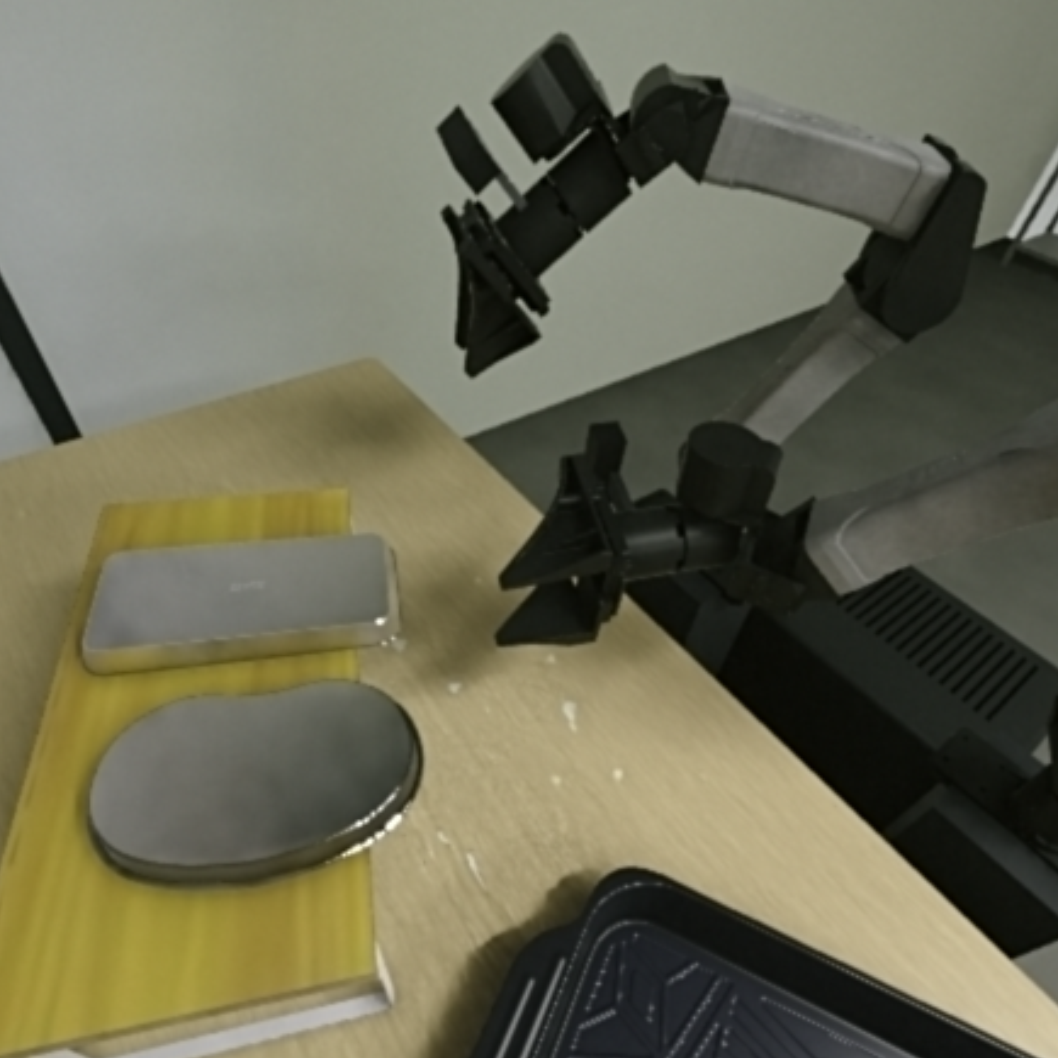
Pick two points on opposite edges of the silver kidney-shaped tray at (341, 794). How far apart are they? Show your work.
True size ≈ 11.9 cm
Edge pixels: (243, 696), (267, 884)
Size in pixels = √((267 - 243)² + (884 - 696)²) = 190 px
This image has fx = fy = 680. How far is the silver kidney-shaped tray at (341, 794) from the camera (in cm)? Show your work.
Distance = focal length · true size / size in pixels = 680 · 11.9 / 190 = 42.6 cm
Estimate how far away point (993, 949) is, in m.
0.564
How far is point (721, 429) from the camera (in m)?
0.512
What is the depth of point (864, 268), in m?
0.616
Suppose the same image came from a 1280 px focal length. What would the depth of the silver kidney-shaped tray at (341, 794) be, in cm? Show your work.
Distance = focal length · true size / size in pixels = 1280 · 11.9 / 190 = 80.2 cm
